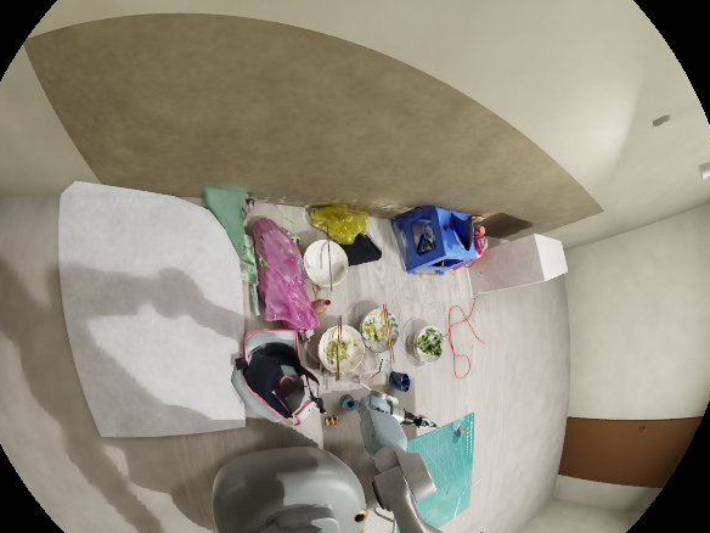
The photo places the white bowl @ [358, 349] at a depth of 1.090 m.
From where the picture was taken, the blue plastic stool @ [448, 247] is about 1.141 m away.
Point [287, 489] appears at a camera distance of 0.620 m.
